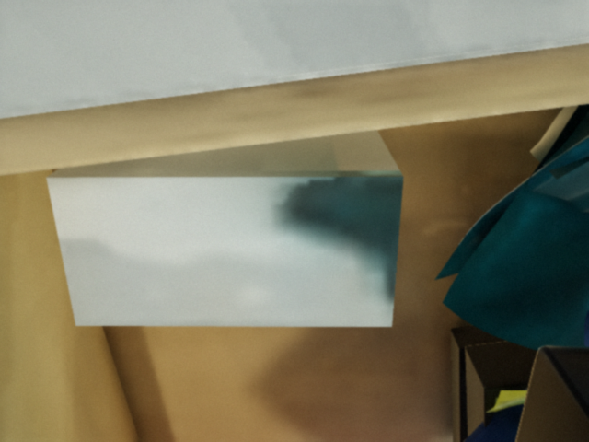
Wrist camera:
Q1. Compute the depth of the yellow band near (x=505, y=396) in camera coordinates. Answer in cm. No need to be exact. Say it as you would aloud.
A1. Sixteen centimetres.

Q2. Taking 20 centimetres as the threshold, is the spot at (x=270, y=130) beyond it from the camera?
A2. No.

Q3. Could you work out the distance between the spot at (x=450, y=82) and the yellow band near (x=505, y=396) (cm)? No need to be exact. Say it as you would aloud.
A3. Eleven centimetres.

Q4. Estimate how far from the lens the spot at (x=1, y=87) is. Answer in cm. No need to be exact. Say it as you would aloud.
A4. Six centimetres.

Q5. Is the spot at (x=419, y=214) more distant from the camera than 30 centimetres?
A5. No.

